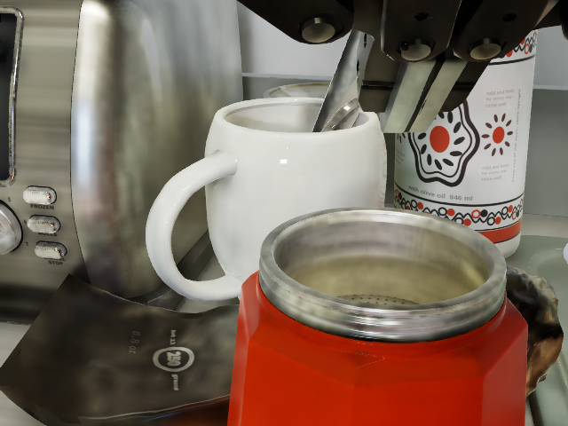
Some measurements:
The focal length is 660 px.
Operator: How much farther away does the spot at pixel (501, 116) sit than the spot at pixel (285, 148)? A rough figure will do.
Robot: 9cm
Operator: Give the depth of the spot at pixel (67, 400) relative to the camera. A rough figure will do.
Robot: 27cm
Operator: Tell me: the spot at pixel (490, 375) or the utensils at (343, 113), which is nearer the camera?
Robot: the spot at pixel (490, 375)
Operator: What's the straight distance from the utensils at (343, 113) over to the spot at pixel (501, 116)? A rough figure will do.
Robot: 10cm
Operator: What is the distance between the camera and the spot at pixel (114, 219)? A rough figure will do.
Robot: 33cm
